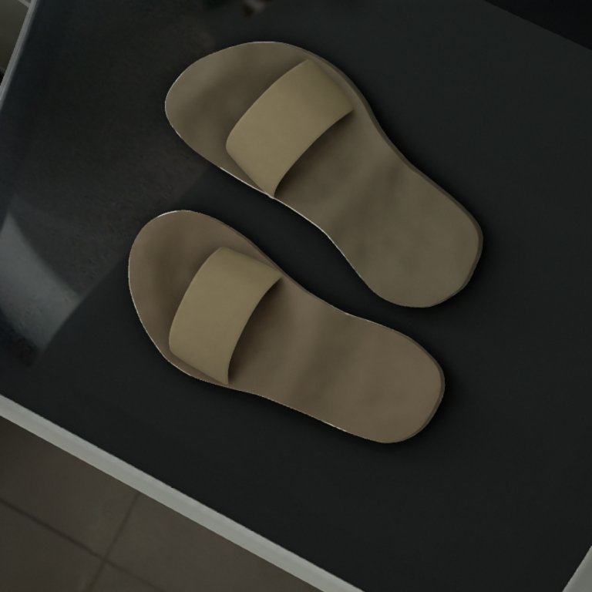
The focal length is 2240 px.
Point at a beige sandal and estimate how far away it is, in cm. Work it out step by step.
Position in the image: (290, 351)
Opposite edges: (130, 252), (420, 430)
Apparent size = sqrt((420 - 130)^2 + (430 - 252)^2) = 340 px
True size ≈ 25.4 cm
Distance from the camera = focal length * true size / apparent size = 2240 * 25.4 / 340 = 167.3 cm
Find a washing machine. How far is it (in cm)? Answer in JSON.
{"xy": [304, 569], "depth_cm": 168.5}
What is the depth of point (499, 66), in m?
1.624
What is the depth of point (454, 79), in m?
1.633
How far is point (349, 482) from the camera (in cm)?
166.2
